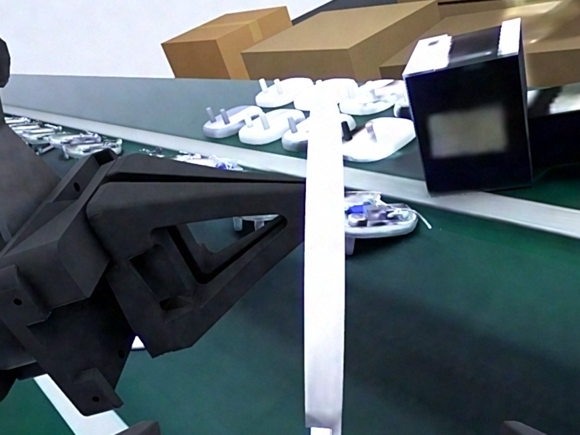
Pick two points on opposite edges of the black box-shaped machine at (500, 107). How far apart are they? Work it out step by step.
True size ~ 18.0 cm
Opposite edges: (484, 28), (518, 187)
Size in the image = sqrt((518 - 484)**2 + (187 - 28)**2) = 163 px
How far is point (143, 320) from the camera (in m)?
0.22
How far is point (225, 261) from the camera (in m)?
0.24
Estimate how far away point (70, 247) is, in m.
0.18
